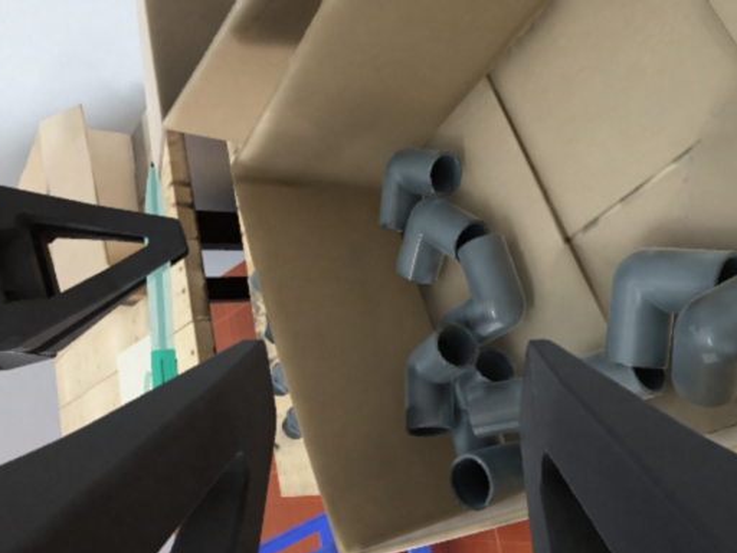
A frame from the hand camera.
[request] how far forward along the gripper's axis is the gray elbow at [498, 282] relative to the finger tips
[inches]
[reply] 7.8
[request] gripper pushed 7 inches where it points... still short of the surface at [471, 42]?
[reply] yes
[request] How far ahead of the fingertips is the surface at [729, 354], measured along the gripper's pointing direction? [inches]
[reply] 3.9
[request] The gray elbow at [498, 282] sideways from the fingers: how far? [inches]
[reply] 1.7 to the right
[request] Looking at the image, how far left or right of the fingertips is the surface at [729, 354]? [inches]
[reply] 4.1 to the right
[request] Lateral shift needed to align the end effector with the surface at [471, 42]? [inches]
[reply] 1.2 to the right
